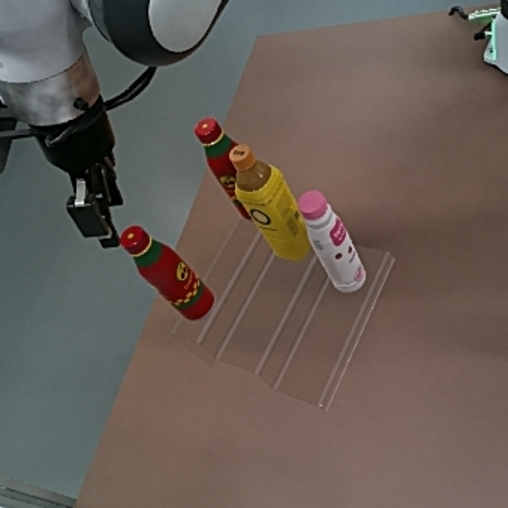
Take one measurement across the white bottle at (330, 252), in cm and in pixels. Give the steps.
Physical span ≈ 5.4 cm
Edge pixels: (319, 258), (351, 243)
Apparent span = √((351 − 319)² + (258 − 243)²) = 35 px
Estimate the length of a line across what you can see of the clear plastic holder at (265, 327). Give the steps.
Physical span ≈ 26.8 cm
Edge pixels: (208, 268), (361, 336)
Apparent span = √((361 − 208)² + (336 − 268)²) = 167 px
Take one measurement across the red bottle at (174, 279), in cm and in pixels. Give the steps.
Physical span ≈ 5.5 cm
Edge pixels: (160, 294), (188, 266)
Apparent span = √((188 − 160)² + (294 − 266)²) = 40 px
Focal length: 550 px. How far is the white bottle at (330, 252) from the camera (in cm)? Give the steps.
Depth = focal length × physical span / apparent span = 550 × 5.4 / 35 = 84.9 cm
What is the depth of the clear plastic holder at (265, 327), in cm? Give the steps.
Depth = focal length × physical span / apparent span = 550 × 26.8 / 167 = 88.3 cm
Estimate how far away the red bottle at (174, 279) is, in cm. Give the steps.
Depth = focal length × physical span / apparent span = 550 × 5.5 / 40 = 75.6 cm
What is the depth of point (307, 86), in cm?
127.5
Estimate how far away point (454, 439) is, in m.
0.748
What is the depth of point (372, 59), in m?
1.241
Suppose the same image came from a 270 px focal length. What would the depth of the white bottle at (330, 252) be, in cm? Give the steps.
Depth = focal length × physical span / apparent span = 270 × 5.4 / 35 = 41.7 cm
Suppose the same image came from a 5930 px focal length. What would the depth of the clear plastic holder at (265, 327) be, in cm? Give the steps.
Depth = focal length × physical span / apparent span = 5930 × 26.8 / 167 = 951.6 cm
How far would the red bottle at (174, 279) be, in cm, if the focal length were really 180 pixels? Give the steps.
Depth = focal length × physical span / apparent span = 180 × 5.5 / 40 = 24.8 cm
